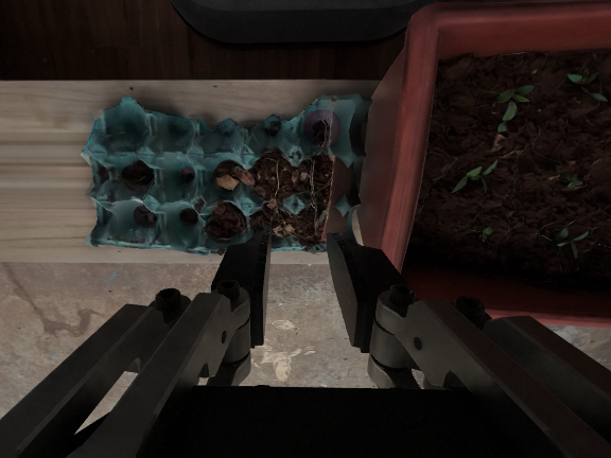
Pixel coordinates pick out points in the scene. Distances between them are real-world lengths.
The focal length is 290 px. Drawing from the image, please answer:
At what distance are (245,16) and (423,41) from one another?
471 mm

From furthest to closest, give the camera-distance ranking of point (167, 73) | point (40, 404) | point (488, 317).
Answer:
1. point (167, 73)
2. point (488, 317)
3. point (40, 404)

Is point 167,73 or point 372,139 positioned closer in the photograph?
point 372,139

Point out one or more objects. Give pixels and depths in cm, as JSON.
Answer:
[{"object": "teal egg carton", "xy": [171, 173], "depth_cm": 31.0}]

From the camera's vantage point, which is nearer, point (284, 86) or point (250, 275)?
point (250, 275)

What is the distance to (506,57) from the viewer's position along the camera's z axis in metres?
0.21

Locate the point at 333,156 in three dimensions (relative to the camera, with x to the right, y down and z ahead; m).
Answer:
(0.026, -0.073, 0.300)

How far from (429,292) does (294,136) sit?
18.5 cm

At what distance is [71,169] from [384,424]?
0.40m

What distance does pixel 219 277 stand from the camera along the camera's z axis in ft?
0.26

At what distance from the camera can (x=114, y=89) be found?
0.29 m

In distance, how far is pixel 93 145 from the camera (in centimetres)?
25.9

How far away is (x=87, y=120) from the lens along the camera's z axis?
295 millimetres

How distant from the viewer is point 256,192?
304mm

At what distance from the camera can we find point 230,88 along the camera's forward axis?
0.30 metres

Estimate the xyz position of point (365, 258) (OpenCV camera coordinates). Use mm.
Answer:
(18, 9, 96)

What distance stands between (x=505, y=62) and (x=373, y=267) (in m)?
0.20

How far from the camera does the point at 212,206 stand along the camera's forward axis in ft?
0.98
